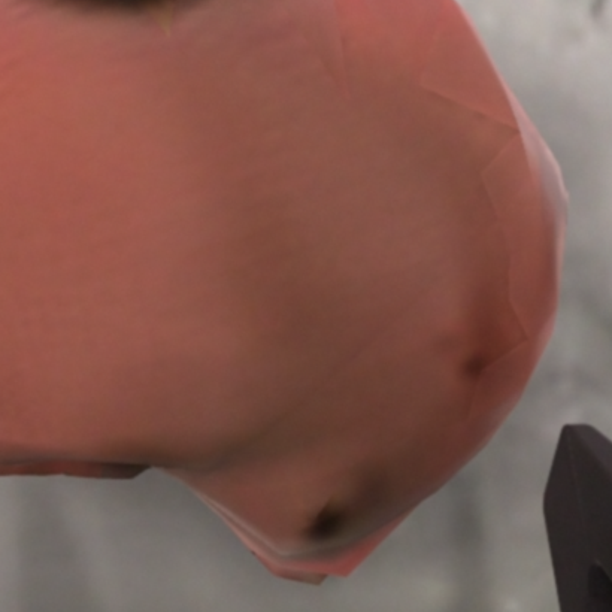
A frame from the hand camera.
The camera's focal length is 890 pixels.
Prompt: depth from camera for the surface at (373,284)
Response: roughly 82 mm

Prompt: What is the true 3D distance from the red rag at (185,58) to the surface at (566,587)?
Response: roughly 70 mm

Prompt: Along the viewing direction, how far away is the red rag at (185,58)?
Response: roughly 85 mm

